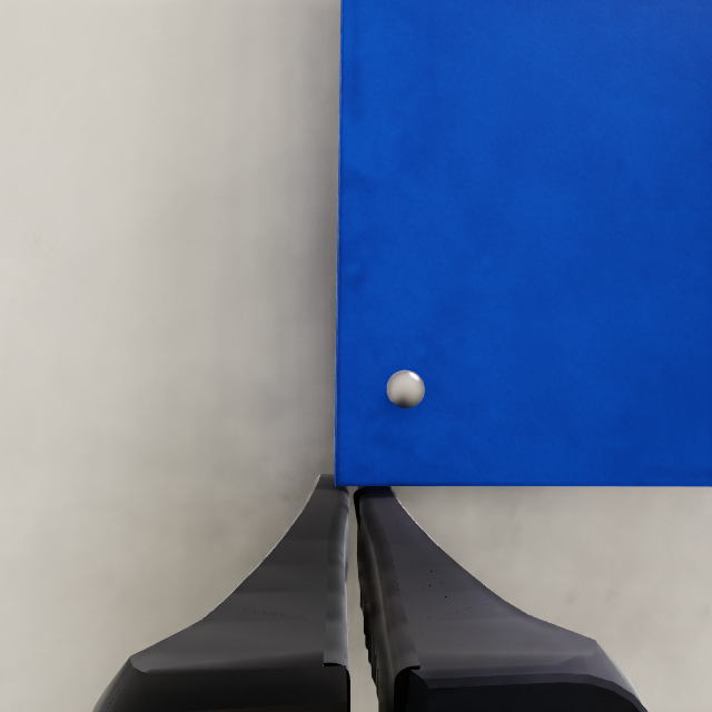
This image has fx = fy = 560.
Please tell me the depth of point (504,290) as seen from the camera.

Roughly 11.3 centimetres from the viewpoint.

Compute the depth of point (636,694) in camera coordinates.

Its depth is about 5.2 centimetres.

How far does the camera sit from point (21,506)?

Estimated at 11.0 centimetres.

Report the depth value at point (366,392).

Approximately 10.6 centimetres.

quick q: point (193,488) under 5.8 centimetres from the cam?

no

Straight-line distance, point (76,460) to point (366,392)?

About 6.2 centimetres.

